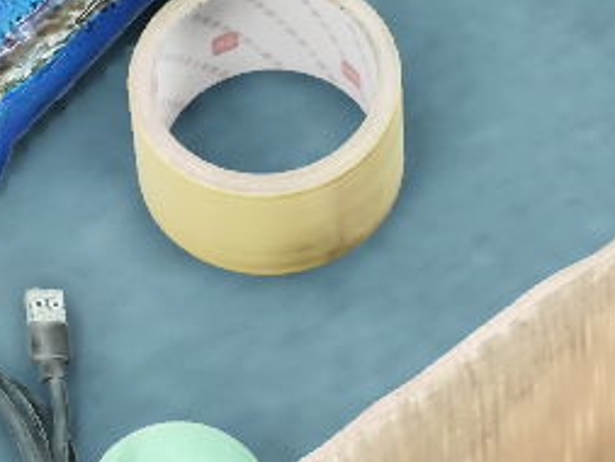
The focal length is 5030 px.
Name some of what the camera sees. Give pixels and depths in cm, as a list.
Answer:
- tape roll (202, 207): 167.0 cm

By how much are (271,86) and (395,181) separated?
6.5cm

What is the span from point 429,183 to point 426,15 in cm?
6.9

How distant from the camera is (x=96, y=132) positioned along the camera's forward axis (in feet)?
5.68

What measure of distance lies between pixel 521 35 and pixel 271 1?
0.10 m

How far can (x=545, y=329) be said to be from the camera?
4.988 ft

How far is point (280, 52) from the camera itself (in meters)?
1.73

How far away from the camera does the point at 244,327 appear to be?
1.69 m

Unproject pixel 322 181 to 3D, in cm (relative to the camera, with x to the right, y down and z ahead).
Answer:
(0.5, -1.6, 165.6)

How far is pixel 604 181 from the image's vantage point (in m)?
1.71

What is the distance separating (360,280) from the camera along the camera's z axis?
66.79 inches

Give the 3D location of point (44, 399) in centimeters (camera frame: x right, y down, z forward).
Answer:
(-8.8, 5.6, 167.7)

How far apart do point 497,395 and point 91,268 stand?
22.2 cm

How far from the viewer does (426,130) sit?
172.7 centimetres

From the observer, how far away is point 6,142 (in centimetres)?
171.2
